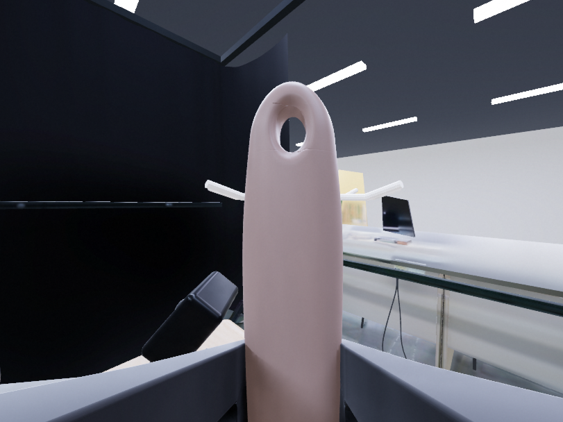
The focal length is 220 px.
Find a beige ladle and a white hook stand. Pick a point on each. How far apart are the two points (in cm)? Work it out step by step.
Beige ladle: pixel (289, 379), depth ≈ 4.5 cm
White hook stand: pixel (382, 191), depth ≈ 9.7 cm
Gap across the image ≈ 5.7 cm
Depth gap = 9.7 − 4.5 = 5.2 cm
Distance = √(gap across the image² + depth gap²) = √(5.7² + 5.2²) = 7.7 cm
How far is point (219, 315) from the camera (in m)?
0.115
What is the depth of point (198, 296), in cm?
11.5
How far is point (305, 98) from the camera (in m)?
0.052
